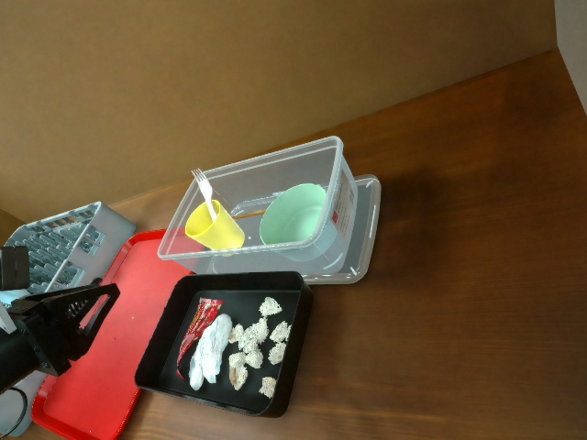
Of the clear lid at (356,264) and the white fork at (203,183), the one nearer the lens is the clear lid.
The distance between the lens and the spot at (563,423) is 31.4 centimeters.
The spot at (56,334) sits 35.0 centimeters from the camera.
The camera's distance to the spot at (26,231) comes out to 115.6 centimeters.
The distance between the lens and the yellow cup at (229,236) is 63.5 centimeters.
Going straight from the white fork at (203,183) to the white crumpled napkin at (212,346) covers 27.0 centimeters.
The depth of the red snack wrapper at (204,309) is 62.4 centimeters.
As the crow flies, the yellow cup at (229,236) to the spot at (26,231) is 89.1 centimeters.
